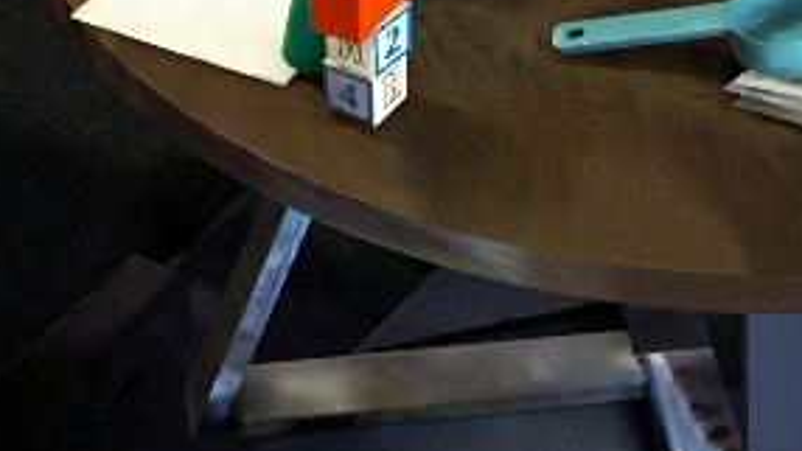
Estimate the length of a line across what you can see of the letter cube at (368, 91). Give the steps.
True span ≈ 3.9 cm
Opposite edges: (325, 93), (406, 90)
Span in the image = √((406 − 325)² + (93 − 90)²) = 81 px
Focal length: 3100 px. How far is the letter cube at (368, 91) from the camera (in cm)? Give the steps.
Distance = focal length × true span / span in the image = 3100 × 3.9 / 81 = 149.3 cm
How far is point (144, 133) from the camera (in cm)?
313.4
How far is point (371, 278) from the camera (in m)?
2.95
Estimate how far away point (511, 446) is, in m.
1.91
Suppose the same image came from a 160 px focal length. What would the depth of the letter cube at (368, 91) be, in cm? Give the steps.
Distance = focal length × true span / span in the image = 160 × 3.9 / 81 = 7.7 cm
